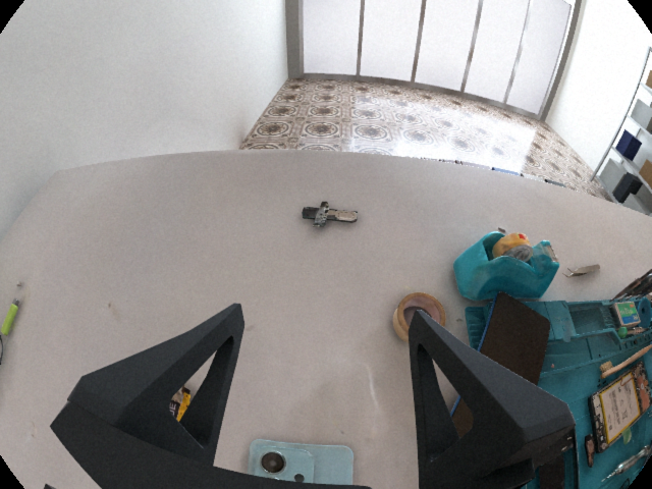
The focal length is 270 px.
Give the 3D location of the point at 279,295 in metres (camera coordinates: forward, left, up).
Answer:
(0.250, 0.044, -0.049)

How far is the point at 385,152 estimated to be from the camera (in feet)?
6.024

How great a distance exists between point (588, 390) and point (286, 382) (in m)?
0.329

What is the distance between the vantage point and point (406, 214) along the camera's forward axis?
325 mm

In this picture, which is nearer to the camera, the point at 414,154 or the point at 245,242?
the point at 245,242

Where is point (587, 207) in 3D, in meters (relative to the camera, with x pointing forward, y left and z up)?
(0.368, -0.551, 0.078)

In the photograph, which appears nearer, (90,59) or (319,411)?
(319,411)

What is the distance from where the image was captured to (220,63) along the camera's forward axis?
1.301m

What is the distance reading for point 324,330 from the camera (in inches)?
9.00

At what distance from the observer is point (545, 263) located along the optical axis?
0.723 ft

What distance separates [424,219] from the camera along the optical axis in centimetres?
32.0

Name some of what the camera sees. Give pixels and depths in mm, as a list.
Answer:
- beige tape roll (430,305): 232 mm
- teal tape dispenser (511,277): 220 mm

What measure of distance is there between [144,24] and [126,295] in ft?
3.518

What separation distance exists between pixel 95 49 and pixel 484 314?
1.123 metres

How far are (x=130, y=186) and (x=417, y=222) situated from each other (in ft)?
1.495

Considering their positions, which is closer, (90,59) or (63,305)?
(63,305)

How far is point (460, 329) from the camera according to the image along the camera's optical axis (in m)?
0.227

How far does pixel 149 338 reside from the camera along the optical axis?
0.212m
